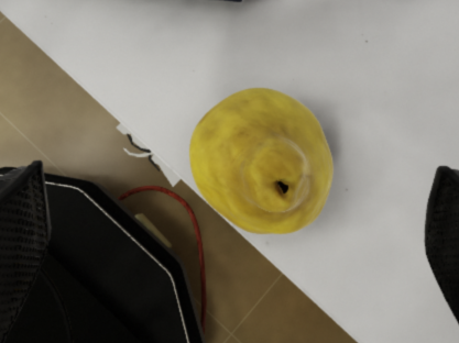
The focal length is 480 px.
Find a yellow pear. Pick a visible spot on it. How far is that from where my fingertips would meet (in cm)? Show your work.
Where the fingertips would meet: pixel (238, 200), depth ~ 12.1 cm
Yellow pear: pixel (284, 150), depth ~ 18.5 cm
Forward = object depth - fingertip depth = 18.5 - 12.1 = 6.4 cm
Right of the fingertips ~ 1.7 cm
Down from the fingertips ~ -0.7 cm
Total distance = sqrt(forward**2 + right**2 + down**2) = sqrt(6.4**2 + 1.7**2 + (-0.7)**2) = 6.7 cm
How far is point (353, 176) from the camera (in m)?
0.268
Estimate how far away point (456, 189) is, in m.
0.106
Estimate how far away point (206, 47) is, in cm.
27.8
